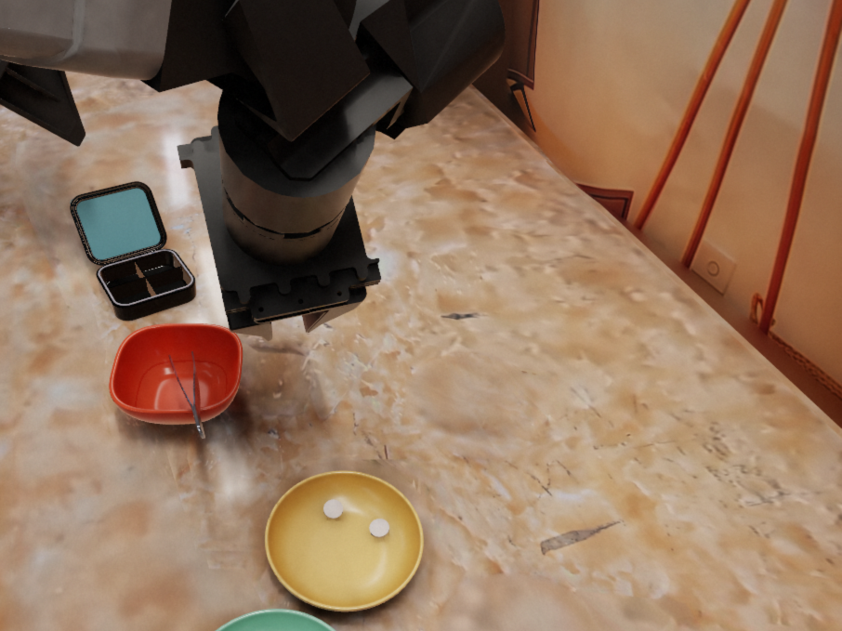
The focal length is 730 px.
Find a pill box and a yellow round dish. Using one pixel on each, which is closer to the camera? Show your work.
Pill box: at (145, 283), depth: about 63.8 cm
Yellow round dish: at (299, 528), depth: about 46.9 cm
Compare the depths: 46.9 < 63.8
Closer: yellow round dish
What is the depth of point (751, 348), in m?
0.63
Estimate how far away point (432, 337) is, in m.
0.62
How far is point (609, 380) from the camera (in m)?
0.59
